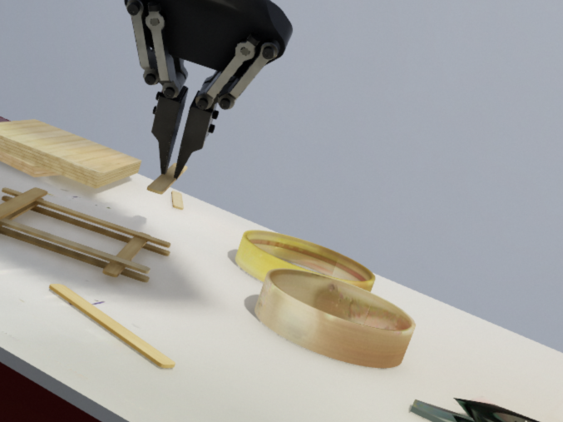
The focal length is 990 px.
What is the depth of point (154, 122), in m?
0.59
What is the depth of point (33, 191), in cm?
63.6
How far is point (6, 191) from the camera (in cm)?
62.7
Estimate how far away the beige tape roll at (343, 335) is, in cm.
55.1
